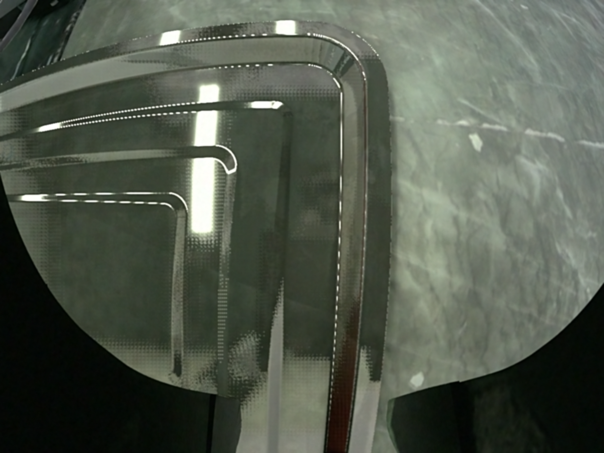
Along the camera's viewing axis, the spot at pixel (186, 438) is 4.7 cm out.
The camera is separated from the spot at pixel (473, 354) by 11.7 cm.
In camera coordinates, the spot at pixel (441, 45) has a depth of 13.2 cm.
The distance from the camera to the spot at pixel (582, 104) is 12.4 cm.
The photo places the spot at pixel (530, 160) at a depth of 12.4 cm.
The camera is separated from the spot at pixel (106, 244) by 12.8 cm.
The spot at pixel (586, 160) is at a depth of 12.1 cm.
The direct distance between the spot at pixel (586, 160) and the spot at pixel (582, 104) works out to 3.9 cm.
